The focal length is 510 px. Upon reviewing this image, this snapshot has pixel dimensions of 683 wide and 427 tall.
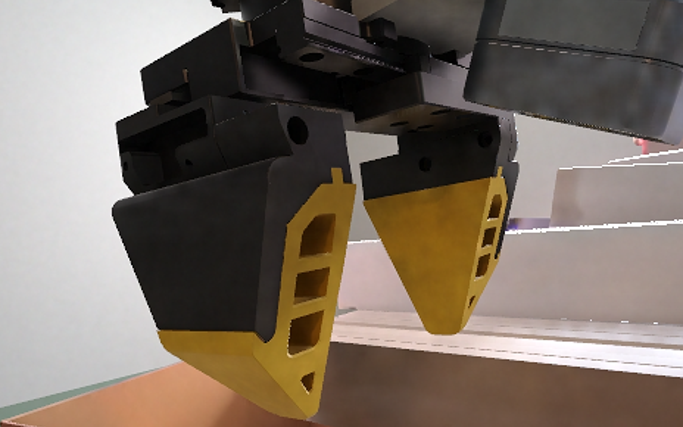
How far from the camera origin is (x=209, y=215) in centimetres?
10.8

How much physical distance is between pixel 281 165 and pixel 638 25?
68mm

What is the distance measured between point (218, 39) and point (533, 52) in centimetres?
7.2

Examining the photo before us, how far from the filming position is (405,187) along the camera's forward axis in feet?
0.65

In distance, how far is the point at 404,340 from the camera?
268 mm

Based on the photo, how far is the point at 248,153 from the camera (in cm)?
10.9

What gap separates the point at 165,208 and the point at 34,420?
2.090 ft

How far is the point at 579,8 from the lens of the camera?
0.296ft

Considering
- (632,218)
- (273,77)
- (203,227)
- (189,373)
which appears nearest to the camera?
(203,227)

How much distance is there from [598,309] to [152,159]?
26.0cm

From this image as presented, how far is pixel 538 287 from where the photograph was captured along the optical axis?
0.31 meters

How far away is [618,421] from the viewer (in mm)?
183

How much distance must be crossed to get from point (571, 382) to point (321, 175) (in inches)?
5.95

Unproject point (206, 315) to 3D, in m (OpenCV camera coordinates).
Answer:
(-0.029, 0.023, 0.113)

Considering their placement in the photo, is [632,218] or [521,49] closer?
[521,49]

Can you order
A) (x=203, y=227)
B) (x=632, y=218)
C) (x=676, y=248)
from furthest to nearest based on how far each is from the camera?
(x=632, y=218)
(x=676, y=248)
(x=203, y=227)

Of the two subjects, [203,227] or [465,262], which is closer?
[203,227]

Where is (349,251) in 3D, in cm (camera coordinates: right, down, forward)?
(0.7, 3.1, 41.6)

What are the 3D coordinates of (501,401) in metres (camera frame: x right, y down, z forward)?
(0.071, 0.083, 0.216)

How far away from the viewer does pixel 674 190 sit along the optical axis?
0.49m

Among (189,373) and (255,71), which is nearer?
(255,71)

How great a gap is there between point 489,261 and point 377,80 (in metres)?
0.09

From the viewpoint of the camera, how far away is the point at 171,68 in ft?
0.45
